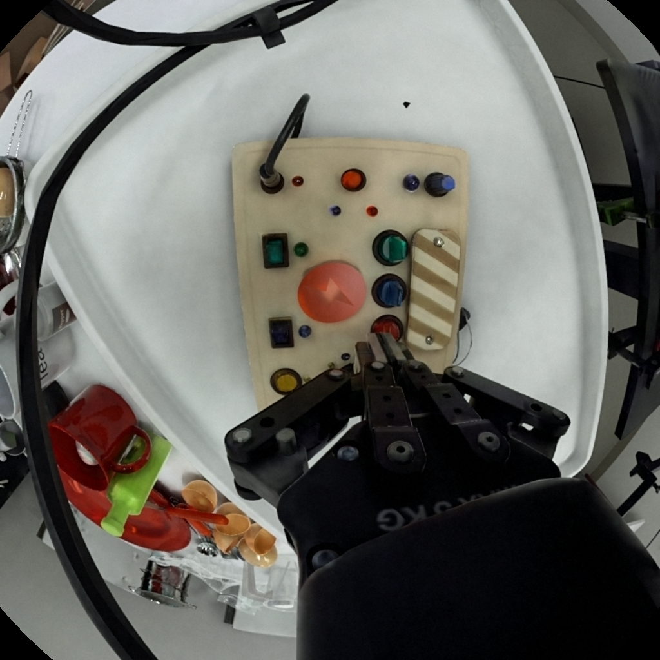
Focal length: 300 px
Q1. If I wanted my jaws lined up with the spot at (210,60), how far would I slide sideways? Measure in cm.
A1. left 11.4 cm

Q2. If I wanted my jaws lined up with the spot at (312,111), how far would I slide sideways? Measure in cm.
A2. left 3.7 cm

Q3. How far above or below the gripper's pointing line is the spot at (210,60) in the wrist camera image? Measure in cm.
A3. up 20.6 cm

